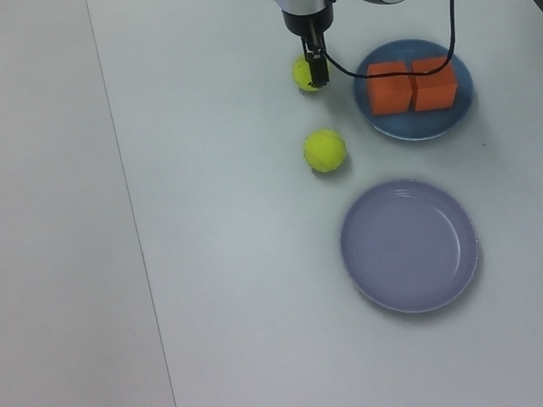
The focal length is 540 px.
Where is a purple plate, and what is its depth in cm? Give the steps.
Pixel: (433, 237)
Edges: (338, 245), (478, 245)
Apparent span = 478 - 338 = 140 px
Physical span ≈ 20.0 cm
Depth = focal length · physical span / apparent span = 540 · 20.0 / 140 = 77.1 cm
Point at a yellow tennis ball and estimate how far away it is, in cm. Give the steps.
Pixel: (317, 147)
Edges: (324, 128), (324, 171)
Apparent span = 171 - 128 = 43 px
Physical span ≈ 6.8 cm
Depth = focal length · physical span / apparent span = 540 · 6.8 / 43 = 85.4 cm
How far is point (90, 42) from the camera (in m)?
1.055
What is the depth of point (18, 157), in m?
0.945
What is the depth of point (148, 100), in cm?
97.5
